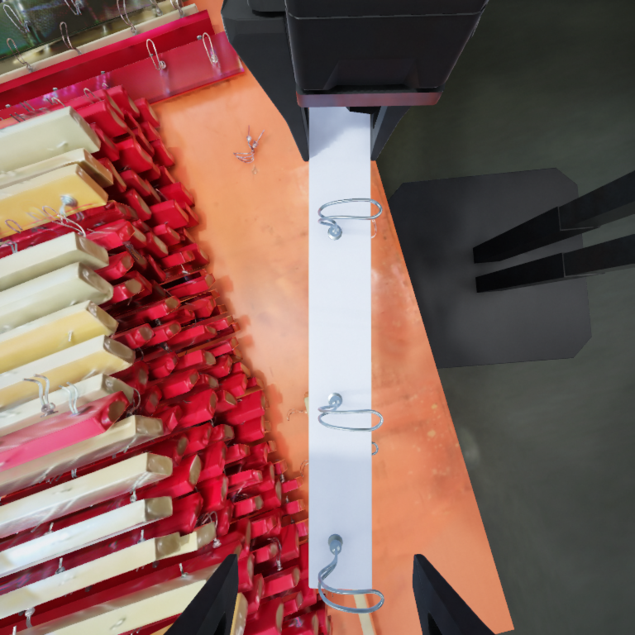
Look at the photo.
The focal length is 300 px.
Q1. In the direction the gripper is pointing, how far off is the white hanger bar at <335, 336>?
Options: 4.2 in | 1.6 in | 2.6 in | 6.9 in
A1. 2.6 in

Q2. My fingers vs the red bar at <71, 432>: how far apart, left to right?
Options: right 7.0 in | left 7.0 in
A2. left 7.0 in

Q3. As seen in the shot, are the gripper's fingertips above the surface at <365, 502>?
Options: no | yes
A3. no

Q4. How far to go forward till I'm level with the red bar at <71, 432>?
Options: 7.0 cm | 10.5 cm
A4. 10.5 cm

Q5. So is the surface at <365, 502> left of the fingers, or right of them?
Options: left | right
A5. right

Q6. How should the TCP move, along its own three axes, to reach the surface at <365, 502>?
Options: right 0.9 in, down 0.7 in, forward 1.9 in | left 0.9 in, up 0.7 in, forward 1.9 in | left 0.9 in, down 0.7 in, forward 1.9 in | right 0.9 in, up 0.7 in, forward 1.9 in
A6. right 0.9 in, down 0.7 in, forward 1.9 in

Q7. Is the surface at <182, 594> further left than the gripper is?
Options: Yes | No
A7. Yes

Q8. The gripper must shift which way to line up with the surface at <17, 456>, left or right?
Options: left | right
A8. left

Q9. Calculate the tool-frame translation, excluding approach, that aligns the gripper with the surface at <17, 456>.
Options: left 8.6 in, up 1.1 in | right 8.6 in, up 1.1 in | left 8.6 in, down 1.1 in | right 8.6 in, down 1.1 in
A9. left 8.6 in, down 1.1 in

